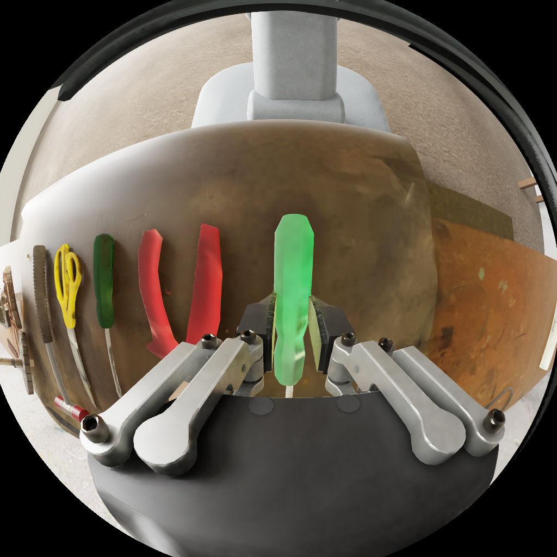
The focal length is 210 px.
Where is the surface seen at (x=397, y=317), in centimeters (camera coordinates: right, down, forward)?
(10.8, 3.6, 16.2)

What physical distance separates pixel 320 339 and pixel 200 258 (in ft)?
0.39

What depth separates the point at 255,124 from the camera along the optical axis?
0.18m

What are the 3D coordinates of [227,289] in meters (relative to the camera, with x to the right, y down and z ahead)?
(-0.042, 0.009, 0.166)

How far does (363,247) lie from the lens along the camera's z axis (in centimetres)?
16.2

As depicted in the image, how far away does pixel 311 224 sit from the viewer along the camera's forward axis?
163mm

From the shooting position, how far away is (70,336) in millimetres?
168

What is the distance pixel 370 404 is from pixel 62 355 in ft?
1.31

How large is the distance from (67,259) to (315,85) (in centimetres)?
48.9

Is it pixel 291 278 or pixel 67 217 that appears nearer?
pixel 291 278

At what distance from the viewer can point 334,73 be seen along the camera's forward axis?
0.25 meters

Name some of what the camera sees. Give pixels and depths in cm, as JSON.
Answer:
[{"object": "green handled screwdriver", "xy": [103, 295], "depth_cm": 15.1}, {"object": "red handled pliers", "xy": [210, 317], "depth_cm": 15.8}, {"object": "yellow handled scissors", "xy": [68, 293], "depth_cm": 16.2}]

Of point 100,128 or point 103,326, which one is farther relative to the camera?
point 100,128

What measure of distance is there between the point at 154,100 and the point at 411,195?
1.30m

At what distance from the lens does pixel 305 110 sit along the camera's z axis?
296mm

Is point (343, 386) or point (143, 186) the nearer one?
point (343, 386)

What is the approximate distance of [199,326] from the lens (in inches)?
6.25

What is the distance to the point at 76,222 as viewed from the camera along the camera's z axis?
0.17 m
